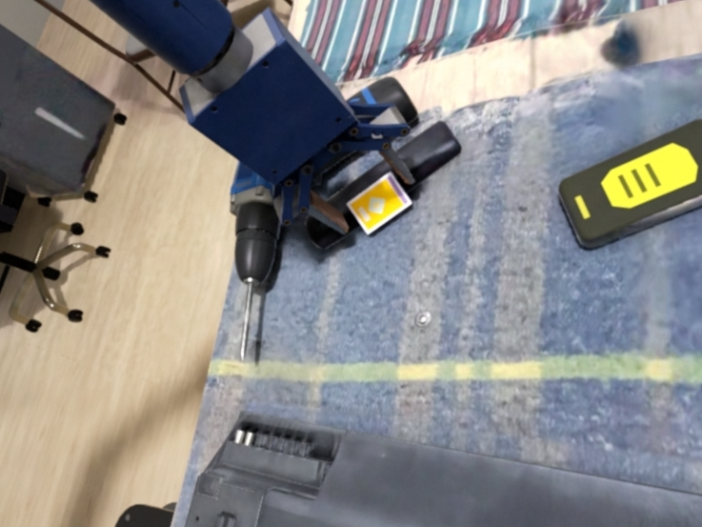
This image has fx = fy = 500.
Width-wise, the matchbox comes in at 1.4 inches.
The maximum extent of the matchbox is roughly 2.1 inches.
As the crow flies, the matchbox near (382, 196) to the cordless drill near (263, 214) is 5.1 inches.
